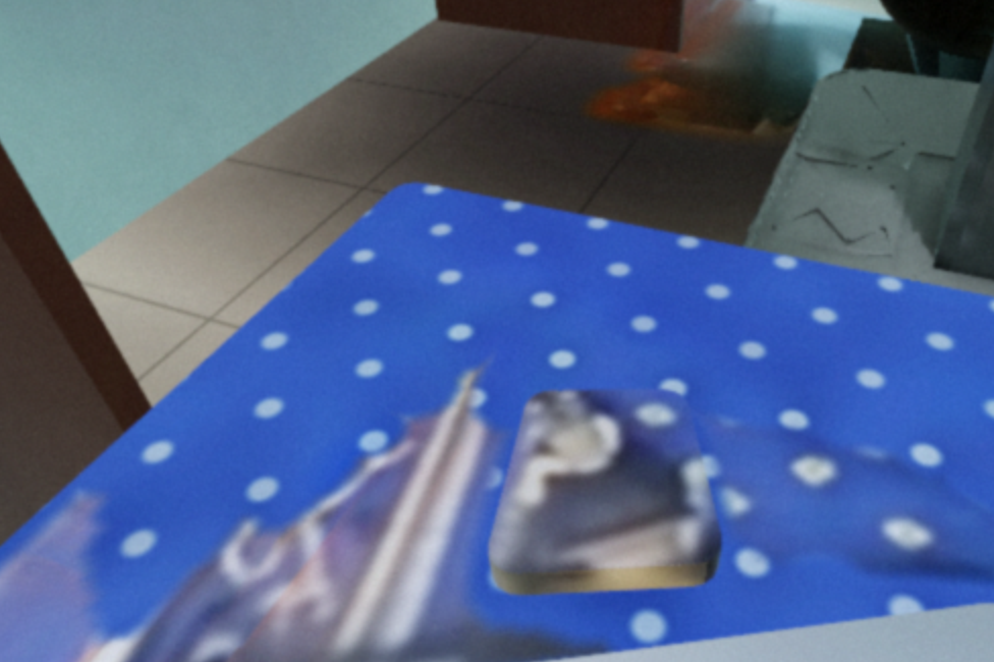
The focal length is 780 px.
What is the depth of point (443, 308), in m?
0.219
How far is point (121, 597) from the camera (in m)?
0.154
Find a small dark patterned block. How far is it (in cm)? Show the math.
Position in the image: (648, 502)
Edge pixels: (503, 491), (710, 491)
Size in pixels = 710 − 503 = 207 px
True size ≈ 4.3 cm
Depth = focal length × true size / size in pixels = 780 × 4.3 / 207 = 16.2 cm
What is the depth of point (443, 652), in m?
0.145
